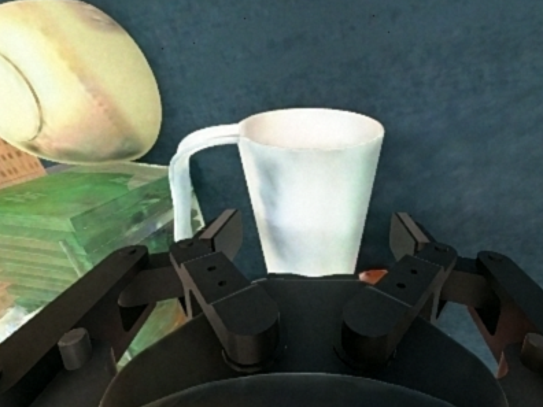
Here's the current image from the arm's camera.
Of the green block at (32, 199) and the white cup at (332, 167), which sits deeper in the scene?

The green block.

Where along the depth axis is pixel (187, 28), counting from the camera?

~0.181 m.

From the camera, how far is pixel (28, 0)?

~0.188 m.

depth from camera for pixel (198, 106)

~0.206 m.

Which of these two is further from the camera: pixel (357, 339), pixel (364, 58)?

Pixel (364, 58).

